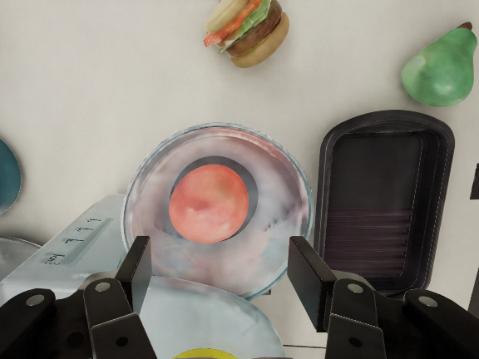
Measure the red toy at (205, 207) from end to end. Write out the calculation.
Actual size ≈ 5.4 cm
Endpoints: (180, 233), (238, 175)
Size in the image = √((238 - 180)² + (233 - 175)²) = 82 px
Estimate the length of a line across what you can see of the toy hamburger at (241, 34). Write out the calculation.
Actual size ≈ 8.8 cm
Endpoints: (206, 34), (287, 34)
Size in the image = 287 - 206 = 81 px
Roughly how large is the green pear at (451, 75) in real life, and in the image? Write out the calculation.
Actual size ≈ 6.7 cm
Endpoints: (429, 44), (466, 97)
Size in the image = √((466 - 429)² + (97 - 44)²) = 65 px
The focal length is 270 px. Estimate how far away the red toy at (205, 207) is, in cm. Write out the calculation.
Depth = focal length · actual size / size in the image = 270 · 5.4 / 82 = 17.8 cm
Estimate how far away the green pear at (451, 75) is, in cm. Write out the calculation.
Depth = focal length · actual size / size in the image = 270 · 6.7 / 65 = 27.8 cm
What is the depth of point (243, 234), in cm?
21.2
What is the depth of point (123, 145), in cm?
34.9
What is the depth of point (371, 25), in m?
0.31
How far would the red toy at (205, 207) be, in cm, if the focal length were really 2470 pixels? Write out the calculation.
Depth = focal length · actual size / size in the image = 2470 · 5.4 / 82 = 162.7 cm
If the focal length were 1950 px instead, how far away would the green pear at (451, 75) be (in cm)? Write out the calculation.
Depth = focal length · actual size / size in the image = 1950 · 6.7 / 65 = 201.0 cm
